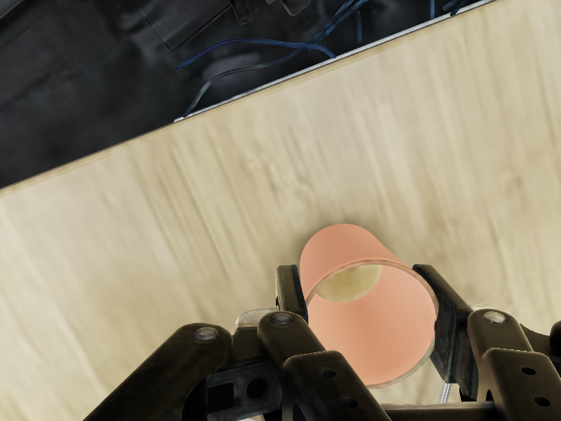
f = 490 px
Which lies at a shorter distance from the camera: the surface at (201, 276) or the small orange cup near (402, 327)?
The small orange cup near (402, 327).
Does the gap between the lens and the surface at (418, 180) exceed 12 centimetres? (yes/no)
Yes.
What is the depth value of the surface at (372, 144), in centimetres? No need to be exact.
Approximately 19 centimetres.
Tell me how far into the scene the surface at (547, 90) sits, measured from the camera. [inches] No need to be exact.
Approximately 7 inches.
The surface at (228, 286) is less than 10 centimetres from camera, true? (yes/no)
No.
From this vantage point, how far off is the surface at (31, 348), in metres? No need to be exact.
Approximately 0.21 metres.
